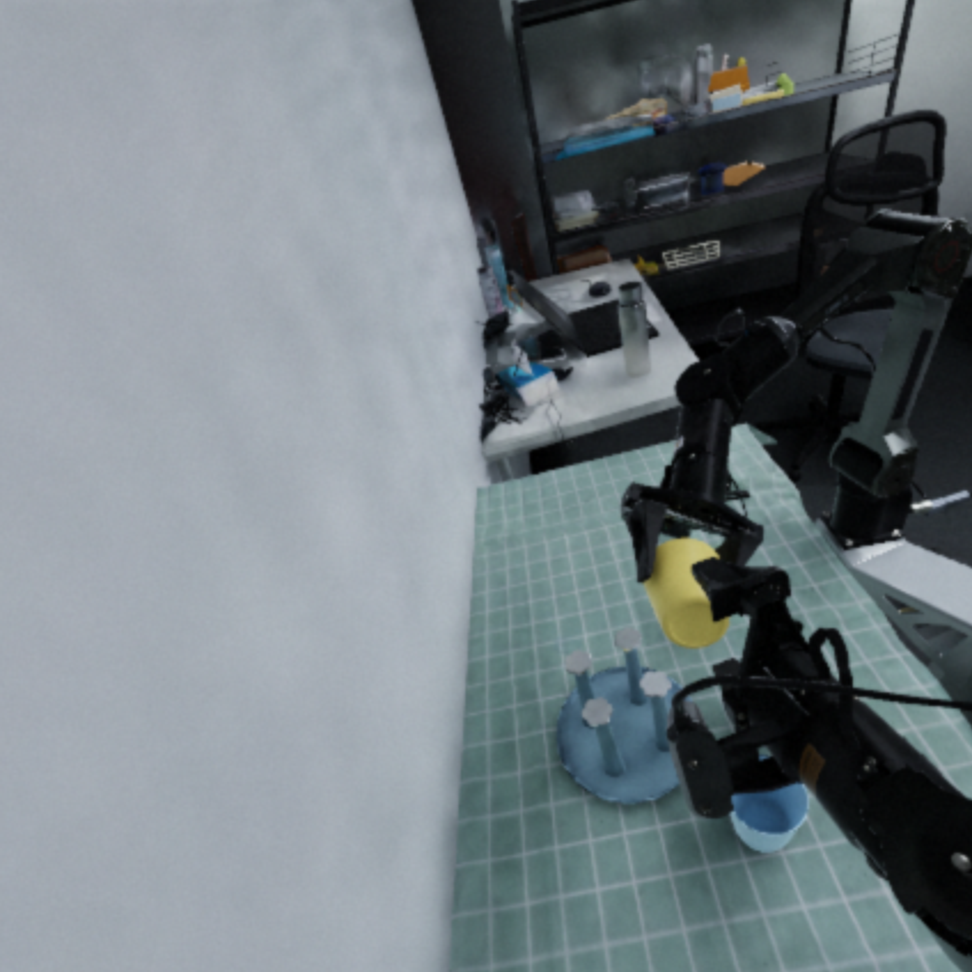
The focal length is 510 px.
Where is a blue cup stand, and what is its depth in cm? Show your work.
Pixel: (633, 750)
Edges: (616, 802), (620, 630)
Span in pixels = √((620 - 616)² + (802 - 630)²) = 172 px
Physical span ≈ 20.0 cm
Distance = focal length × physical span / span in pixels = 510 × 20.0 / 172 = 59.3 cm
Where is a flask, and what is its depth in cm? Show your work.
Pixel: (633, 306)
Edges: (629, 282), (639, 378)
Span in pixels = √((639 - 629)² + (378 - 282)²) = 97 px
Physical span ≈ 23.7 cm
Distance = focal length × physical span / span in pixels = 510 × 23.7 / 97 = 124.6 cm
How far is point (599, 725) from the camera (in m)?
0.55
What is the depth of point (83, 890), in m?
0.21
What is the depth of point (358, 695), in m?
0.46
